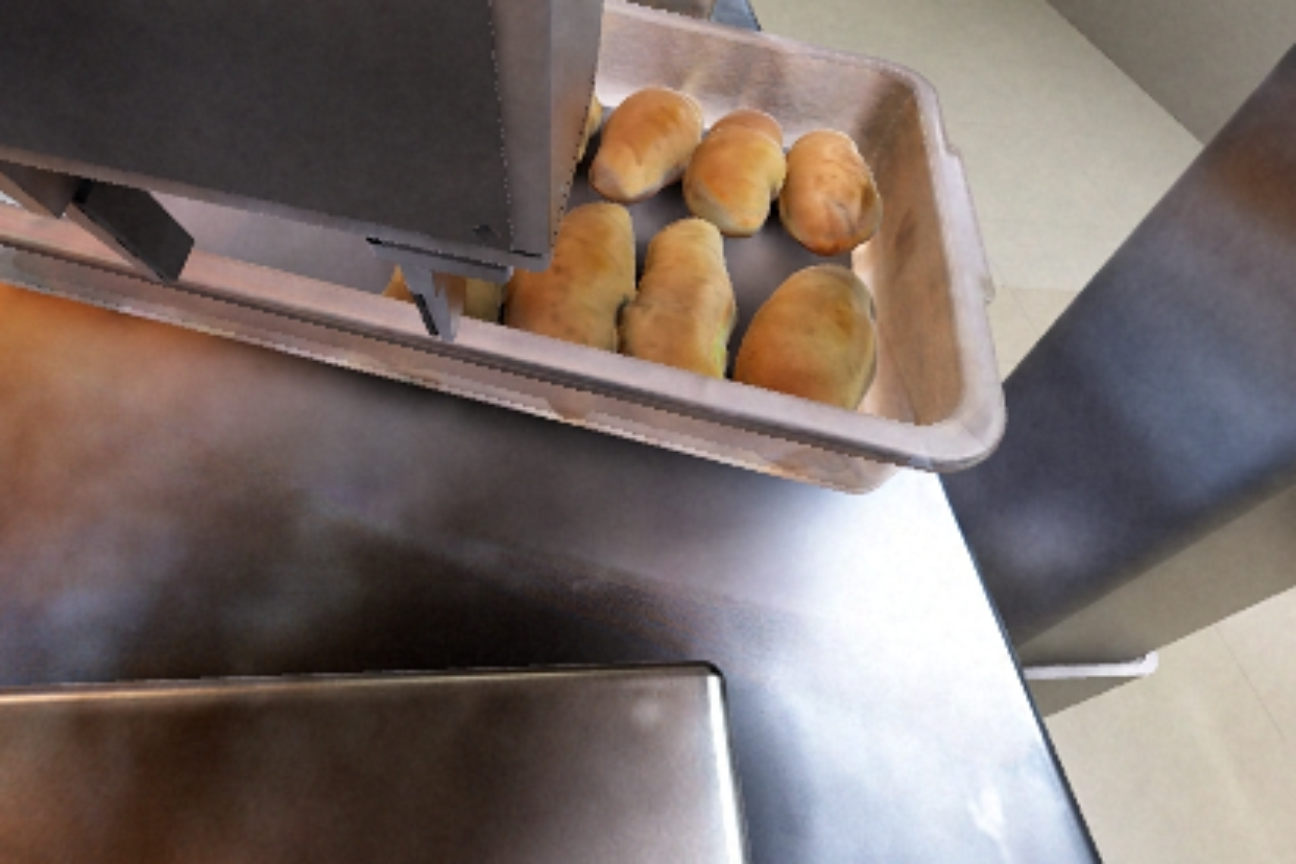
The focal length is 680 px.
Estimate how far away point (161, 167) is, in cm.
10.5
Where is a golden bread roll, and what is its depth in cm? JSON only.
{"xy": [646, 139], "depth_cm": 42.9}
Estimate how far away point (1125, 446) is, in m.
0.348
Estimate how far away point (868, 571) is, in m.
0.300
